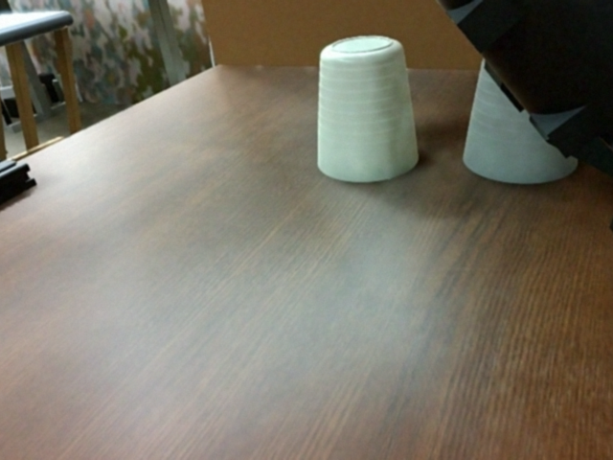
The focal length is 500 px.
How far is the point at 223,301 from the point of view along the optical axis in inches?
10.05

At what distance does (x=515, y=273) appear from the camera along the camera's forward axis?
24.6 cm

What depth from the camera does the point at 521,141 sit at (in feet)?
1.008

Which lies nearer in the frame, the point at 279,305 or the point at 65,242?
the point at 279,305

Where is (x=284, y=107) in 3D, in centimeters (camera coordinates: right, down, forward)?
(-2.2, -12.3, 50.2)

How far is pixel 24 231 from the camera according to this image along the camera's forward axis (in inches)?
13.53

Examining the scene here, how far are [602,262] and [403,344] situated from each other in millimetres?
116

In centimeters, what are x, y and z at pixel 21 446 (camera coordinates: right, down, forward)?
(-11.0, 8.3, 19.6)

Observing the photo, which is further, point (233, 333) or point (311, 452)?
point (233, 333)

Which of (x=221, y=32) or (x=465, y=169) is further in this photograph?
(x=221, y=32)

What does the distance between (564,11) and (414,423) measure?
14.2 cm

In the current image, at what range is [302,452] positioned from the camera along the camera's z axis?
0.178 m

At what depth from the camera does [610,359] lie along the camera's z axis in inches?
7.67

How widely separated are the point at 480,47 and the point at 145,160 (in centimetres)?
35.0

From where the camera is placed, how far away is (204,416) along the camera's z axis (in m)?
0.197

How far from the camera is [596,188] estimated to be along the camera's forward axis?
1.000 ft
